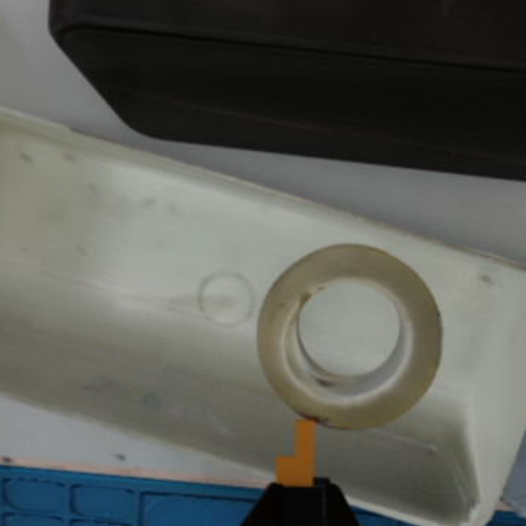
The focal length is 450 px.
[INFO] lateral gap from the fingertips to the clear tape roll located at column 316, row 401: right by 2 mm
